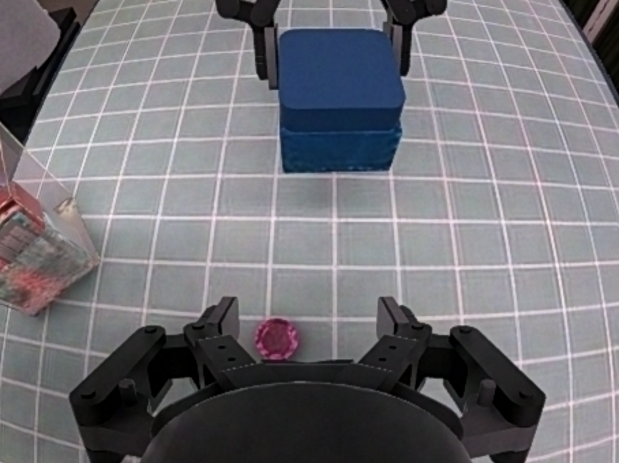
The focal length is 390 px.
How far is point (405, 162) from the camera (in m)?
0.33
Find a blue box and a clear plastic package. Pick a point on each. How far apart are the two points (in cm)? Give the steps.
Blue box: pixel (349, 106), depth: about 17.5 cm
Clear plastic package: pixel (10, 244), depth: about 20.3 cm
Offset across the image: about 22.4 cm
Depth offset = 20.3 - 17.5 = 2.8 cm
Distance = sqrt(offset across the image^2 + depth offset^2) = sqrt(22.4^2 + 2.8^2) = 22.6 cm
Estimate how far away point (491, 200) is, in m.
0.31
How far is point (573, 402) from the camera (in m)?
0.24
